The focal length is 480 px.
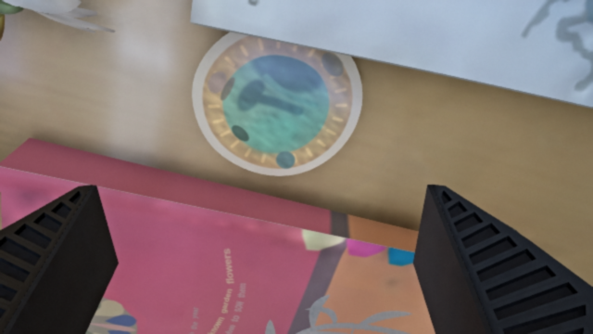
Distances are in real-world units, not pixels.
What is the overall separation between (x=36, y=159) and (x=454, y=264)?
0.511 feet

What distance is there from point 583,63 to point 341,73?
0.07 m

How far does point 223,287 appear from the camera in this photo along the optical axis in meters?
0.21

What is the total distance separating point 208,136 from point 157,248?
0.05 metres

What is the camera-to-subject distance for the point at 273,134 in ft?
0.61

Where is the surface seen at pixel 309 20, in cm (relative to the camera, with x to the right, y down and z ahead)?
(0.3, -4.0, 13.1)

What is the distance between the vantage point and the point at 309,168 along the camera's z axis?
0.637 feet

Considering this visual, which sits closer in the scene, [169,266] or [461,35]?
[461,35]

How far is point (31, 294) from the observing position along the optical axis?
91 mm

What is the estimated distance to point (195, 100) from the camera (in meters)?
0.18

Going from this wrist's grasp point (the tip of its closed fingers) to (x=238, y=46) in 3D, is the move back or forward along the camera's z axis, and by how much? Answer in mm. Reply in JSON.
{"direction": "forward", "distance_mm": 29}

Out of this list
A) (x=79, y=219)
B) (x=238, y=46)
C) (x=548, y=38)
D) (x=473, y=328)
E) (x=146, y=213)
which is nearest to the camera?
(x=473, y=328)

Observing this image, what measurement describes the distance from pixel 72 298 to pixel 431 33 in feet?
0.37

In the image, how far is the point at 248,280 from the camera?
20.6 centimetres

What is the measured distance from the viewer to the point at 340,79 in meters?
0.17

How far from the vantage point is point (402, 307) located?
0.22m

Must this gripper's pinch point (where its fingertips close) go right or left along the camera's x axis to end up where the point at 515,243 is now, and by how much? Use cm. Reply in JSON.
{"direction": "right", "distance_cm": 5.6}

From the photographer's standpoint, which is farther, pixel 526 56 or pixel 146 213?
pixel 146 213

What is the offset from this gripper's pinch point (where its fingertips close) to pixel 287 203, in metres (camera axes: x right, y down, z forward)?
(0.005, 0.007, 0.065)

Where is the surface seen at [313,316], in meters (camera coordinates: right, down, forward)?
(0.008, 0.069, 0.219)

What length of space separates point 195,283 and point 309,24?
12.6 centimetres

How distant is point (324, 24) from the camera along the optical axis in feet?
0.43

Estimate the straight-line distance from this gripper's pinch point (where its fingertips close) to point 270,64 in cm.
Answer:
5.5

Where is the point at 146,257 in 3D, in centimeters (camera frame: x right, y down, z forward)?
(-6.2, 3.7, 19.8)

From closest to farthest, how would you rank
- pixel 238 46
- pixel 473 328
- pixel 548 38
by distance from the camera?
pixel 473 328 → pixel 548 38 → pixel 238 46

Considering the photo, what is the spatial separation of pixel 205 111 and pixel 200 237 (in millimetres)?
52

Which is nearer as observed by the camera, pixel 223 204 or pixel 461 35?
pixel 461 35
